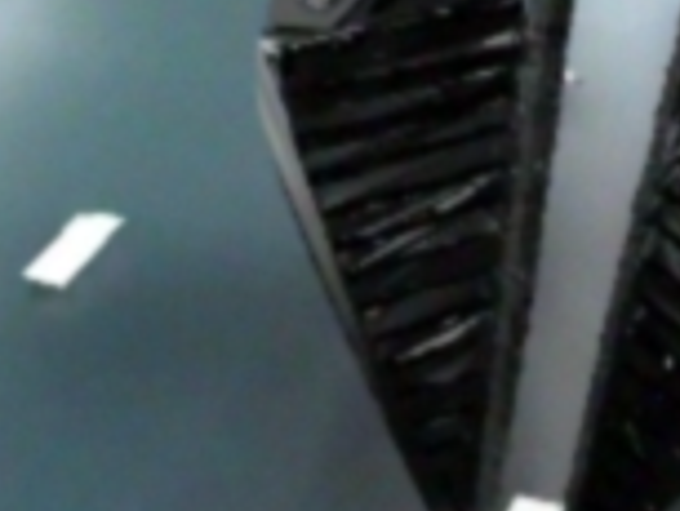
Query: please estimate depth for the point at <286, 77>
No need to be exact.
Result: 16 cm
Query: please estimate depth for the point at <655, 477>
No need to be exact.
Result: 15 cm
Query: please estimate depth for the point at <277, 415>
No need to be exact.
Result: 25 cm
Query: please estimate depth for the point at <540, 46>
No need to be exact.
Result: 15 cm
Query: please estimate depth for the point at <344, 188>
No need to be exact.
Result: 15 cm
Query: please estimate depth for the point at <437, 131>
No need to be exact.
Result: 15 cm
